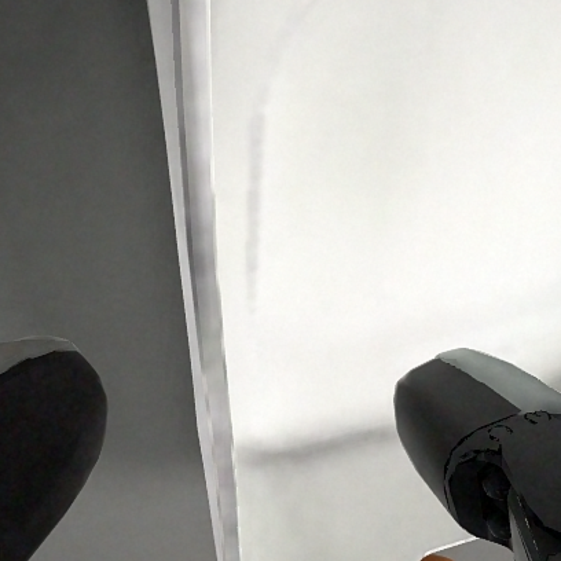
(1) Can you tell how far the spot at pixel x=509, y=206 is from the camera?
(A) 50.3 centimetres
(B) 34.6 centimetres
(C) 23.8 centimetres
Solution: C
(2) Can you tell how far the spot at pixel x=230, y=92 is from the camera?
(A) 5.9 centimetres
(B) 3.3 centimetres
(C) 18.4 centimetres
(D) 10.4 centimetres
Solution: C
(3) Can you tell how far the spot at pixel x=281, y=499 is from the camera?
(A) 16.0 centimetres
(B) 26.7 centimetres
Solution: B
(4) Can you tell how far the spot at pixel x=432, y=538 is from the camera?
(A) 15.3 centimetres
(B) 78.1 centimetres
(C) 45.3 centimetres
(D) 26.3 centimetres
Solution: D
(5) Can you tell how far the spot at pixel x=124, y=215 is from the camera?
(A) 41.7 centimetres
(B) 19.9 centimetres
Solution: B
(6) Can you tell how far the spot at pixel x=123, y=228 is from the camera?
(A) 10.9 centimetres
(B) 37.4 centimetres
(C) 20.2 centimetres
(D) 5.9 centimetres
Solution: C
